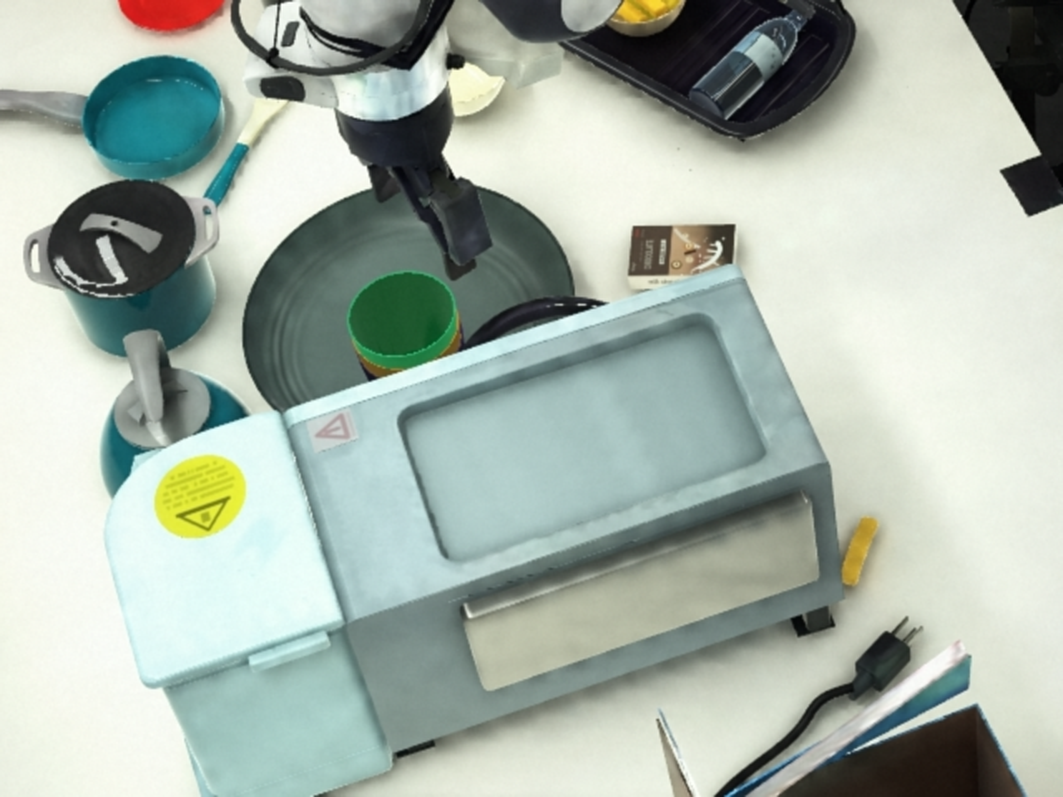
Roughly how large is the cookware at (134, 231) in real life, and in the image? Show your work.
Real size ≈ 11.3 cm
Endpoints: (53, 273), (188, 205)
Size in the image = √((188 − 53)² + (273 − 205)²) = 151 px
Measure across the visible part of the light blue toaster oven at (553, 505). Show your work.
Real size ≈ 45.2 cm
Endpoints: (129, 643), (810, 422)
Size in the image = √((810 − 129)² + (643 − 422)²) = 716 px
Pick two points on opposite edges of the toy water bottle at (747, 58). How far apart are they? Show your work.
Real size ≈ 3.6 cm
Endpoints: (736, 46), (768, 79)
Size in the image = √((768 − 736)² + (79 − 46)²) = 46 px
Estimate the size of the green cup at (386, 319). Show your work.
Real size ≈ 8.0 cm
Endpoints: (347, 319), (456, 319)
Size in the image = 456 − 347 = 109 px
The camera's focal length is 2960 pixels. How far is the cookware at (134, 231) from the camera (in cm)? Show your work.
Depth = focal length × real size ÷ size in the image = 2960 × 11.3 ÷ 151 = 221.5 cm
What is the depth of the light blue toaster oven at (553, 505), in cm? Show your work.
Depth = focal length × real size ÷ size in the image = 2960 × 45.2 ÷ 716 = 186.9 cm
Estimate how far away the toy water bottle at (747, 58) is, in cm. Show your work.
Depth = focal length × real size ÷ size in the image = 2960 × 3.6 ÷ 46 = 231.7 cm
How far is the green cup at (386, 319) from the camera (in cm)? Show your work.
Depth = focal length × real size ÷ size in the image = 2960 × 8.0 ÷ 109 = 217.2 cm
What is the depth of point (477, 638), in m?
1.884
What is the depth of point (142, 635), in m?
1.860
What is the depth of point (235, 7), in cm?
190.7
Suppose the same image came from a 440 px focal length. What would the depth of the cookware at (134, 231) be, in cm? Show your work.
Depth = focal length × real size ÷ size in the image = 440 × 11.3 ÷ 151 = 32.9 cm
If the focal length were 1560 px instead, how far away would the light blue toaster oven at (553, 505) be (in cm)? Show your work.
Depth = focal length × real size ÷ size in the image = 1560 × 45.2 ÷ 716 = 98.5 cm
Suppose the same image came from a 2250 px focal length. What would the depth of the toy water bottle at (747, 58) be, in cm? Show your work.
Depth = focal length × real size ÷ size in the image = 2250 × 3.6 ÷ 46 = 176.1 cm
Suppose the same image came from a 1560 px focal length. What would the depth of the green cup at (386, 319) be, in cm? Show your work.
Depth = focal length × real size ÷ size in the image = 1560 × 8.0 ÷ 109 = 114.5 cm
